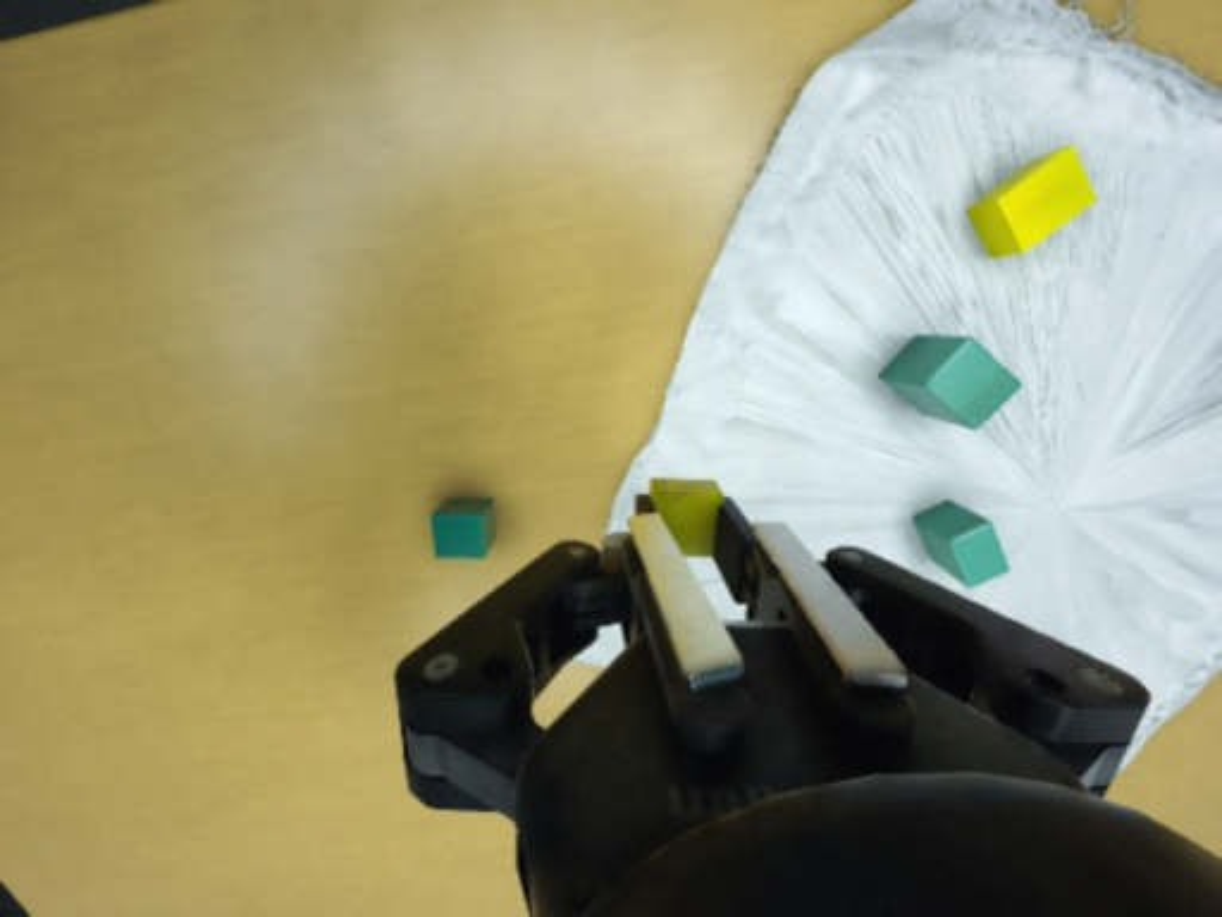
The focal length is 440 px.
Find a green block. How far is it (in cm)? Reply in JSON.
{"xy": [965, 392], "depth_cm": 20.8}
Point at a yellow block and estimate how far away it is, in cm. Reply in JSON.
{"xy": [1013, 206], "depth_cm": 20.3}
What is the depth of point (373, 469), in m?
0.27
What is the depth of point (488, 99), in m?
0.21
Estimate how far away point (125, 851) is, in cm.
37.6
